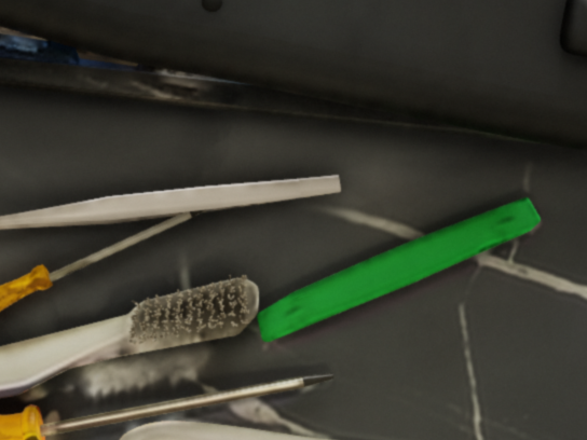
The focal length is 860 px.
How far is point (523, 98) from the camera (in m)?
0.23
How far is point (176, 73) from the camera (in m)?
0.25
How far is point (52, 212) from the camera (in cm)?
24.2
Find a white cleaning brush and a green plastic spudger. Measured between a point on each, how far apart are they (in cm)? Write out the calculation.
White cleaning brush: at (35, 366), depth ≈ 24.2 cm
Green plastic spudger: at (330, 297), depth ≈ 25.0 cm
Difference in the image plane ≈ 8.6 cm
Depth difference = 25.0 − 24.2 = 0.8 cm
Total distance = √(difference in the image plane² + depth difference²) = √(8.6² + 0.8²) = 8.6 cm
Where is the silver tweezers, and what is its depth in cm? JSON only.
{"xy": [117, 211], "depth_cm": 24.4}
